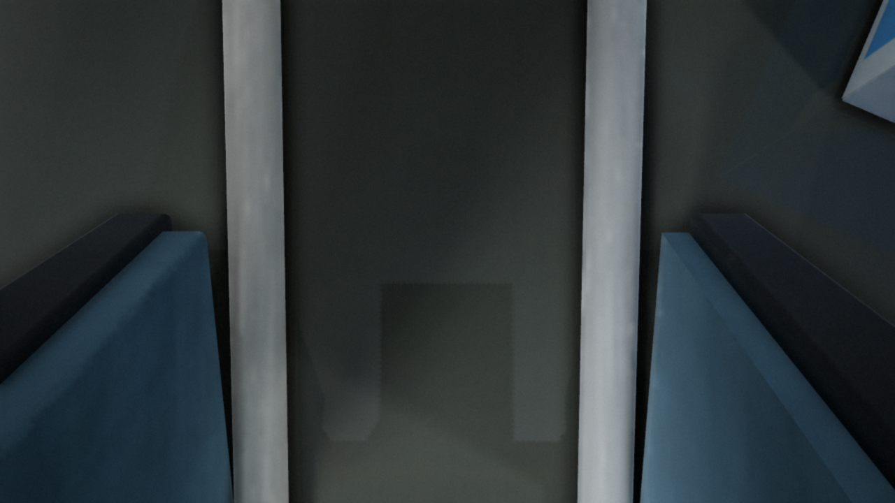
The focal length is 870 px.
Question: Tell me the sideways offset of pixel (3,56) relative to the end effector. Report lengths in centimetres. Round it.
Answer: left by 4 centimetres

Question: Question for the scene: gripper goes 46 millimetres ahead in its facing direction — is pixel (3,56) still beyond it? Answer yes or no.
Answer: no

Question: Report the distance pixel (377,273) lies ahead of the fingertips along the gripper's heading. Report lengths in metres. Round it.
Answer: about 0.01 metres

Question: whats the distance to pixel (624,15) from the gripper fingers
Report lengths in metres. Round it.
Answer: about 0.04 metres

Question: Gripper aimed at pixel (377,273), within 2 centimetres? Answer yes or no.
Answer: yes

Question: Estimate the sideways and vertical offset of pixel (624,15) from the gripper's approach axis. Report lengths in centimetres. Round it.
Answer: right by 2 centimetres, then up by 3 centimetres

